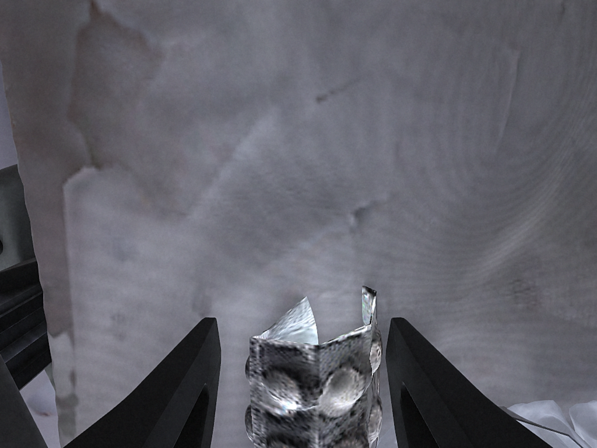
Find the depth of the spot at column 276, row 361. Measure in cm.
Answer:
8.9 centimeters.
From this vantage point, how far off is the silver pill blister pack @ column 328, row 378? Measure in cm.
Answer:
8.5 centimeters.
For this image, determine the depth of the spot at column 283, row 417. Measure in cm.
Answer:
9.1 centimeters.
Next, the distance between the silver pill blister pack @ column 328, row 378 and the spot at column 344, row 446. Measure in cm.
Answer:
1.8 centimeters.
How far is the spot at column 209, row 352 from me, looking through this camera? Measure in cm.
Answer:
8.9 centimeters.
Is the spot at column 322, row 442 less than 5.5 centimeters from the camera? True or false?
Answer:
False.
